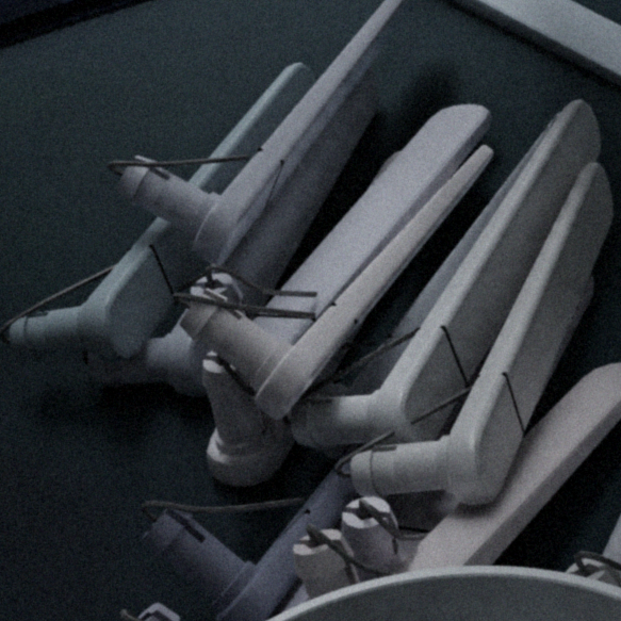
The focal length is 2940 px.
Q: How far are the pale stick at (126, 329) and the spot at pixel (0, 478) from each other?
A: 0.036 metres
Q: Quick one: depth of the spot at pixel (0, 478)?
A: 0.545 metres
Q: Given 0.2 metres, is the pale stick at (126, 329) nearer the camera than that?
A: No
